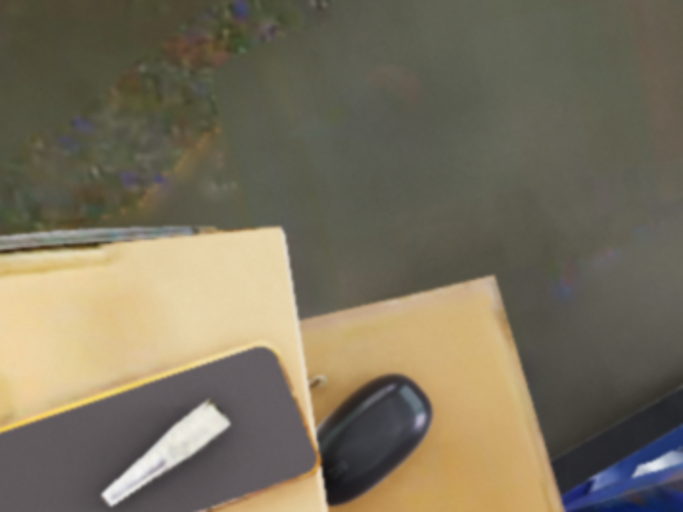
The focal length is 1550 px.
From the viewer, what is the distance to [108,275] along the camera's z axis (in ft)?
2.829

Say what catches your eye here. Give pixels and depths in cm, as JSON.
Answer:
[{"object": "phone", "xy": [35, 491], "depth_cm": 80.9}, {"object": "white tapered cylinder", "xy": [175, 443], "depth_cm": 81.8}, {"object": "black computer mouse", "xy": [365, 455], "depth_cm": 104.4}]

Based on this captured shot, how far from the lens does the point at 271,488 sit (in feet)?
2.759

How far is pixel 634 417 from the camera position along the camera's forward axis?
70.48 inches

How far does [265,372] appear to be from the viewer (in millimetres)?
860

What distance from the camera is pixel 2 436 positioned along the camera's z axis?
813 millimetres

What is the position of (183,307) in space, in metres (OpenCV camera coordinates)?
(-0.087, 0.029, 0.867)

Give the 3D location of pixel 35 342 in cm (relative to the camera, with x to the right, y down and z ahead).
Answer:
(-16.3, 4.7, 84.1)

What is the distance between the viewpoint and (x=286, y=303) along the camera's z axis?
0.883m

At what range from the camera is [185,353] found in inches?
33.81

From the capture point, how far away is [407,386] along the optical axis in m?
1.067
